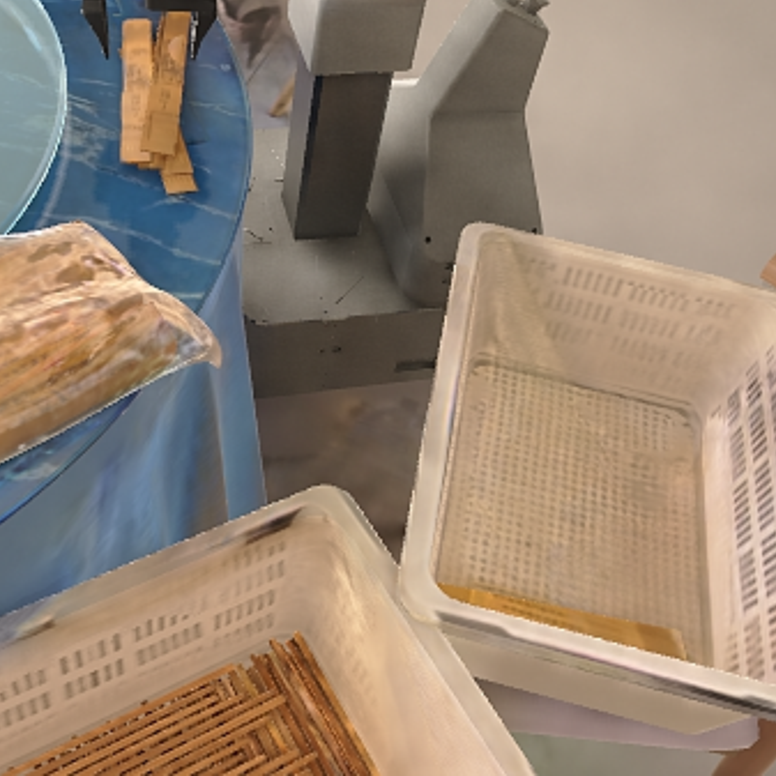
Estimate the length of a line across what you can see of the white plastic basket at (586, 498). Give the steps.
Real span ~ 52.0 cm
Opposite edges: (617, 715), (698, 271)
Apparent span = sqrt((698 - 617)**2 + (715 - 271)**2) = 451 px
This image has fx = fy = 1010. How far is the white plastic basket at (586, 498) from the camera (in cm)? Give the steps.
Depth = focal length * real span / apparent span = 1010 * 52.0 / 451 = 116.5 cm
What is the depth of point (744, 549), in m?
1.08
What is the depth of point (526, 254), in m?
1.22
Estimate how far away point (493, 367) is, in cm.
133.1
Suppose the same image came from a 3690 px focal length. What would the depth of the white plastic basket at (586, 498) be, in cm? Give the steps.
Depth = focal length * real span / apparent span = 3690 * 52.0 / 451 = 425.5 cm
